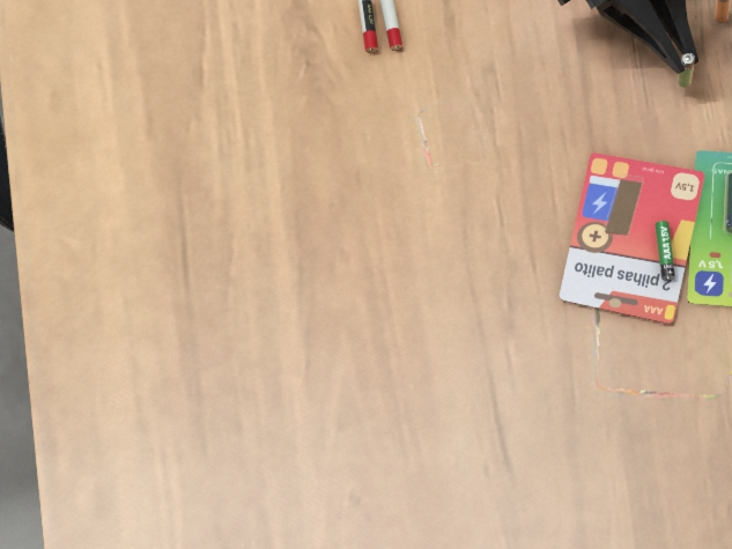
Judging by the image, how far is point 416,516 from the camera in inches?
90.70

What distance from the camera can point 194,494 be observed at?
2320 millimetres

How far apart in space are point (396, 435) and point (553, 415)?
0.115 m

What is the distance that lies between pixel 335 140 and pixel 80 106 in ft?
0.648

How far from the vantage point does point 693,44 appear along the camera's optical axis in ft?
7.719

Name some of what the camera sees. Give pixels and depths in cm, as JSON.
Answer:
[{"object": "red battery pack", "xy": [598, 273], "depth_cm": 235.5}]

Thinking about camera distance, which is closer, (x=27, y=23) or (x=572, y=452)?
(x=572, y=452)

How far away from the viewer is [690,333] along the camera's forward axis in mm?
2339

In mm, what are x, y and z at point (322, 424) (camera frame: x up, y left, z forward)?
(-109, 32, 2333)

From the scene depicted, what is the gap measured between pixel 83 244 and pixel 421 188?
256 mm

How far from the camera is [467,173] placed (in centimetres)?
239.4

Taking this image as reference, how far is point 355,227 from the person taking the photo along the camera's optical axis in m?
2.385

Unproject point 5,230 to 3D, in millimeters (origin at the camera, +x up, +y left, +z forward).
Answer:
(44, 361, 3209)

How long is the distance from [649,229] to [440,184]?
0.160 metres

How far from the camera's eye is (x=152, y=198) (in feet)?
7.886

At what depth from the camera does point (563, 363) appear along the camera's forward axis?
2.337 metres
